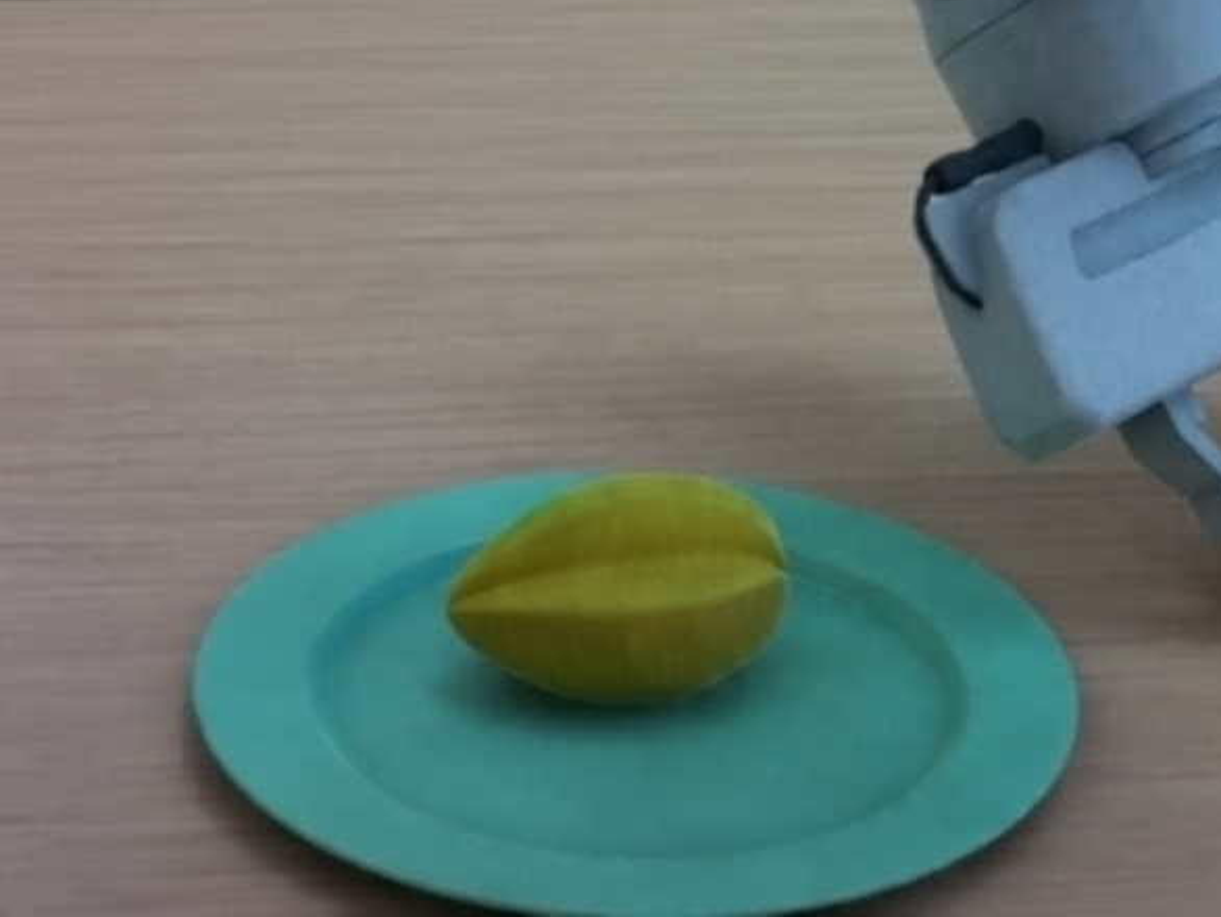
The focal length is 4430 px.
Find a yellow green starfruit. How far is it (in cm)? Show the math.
Pixel: (640, 551)
Edges: (452, 587), (789, 587)
Span in the image = 789 - 452 = 337 px
Physical span: about 9.4 cm
Distance = focal length * physical span / span in the image = 4430 * 9.4 / 337 = 123.6 cm
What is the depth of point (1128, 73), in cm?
129.3
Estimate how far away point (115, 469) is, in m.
1.368
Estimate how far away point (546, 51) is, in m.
1.699
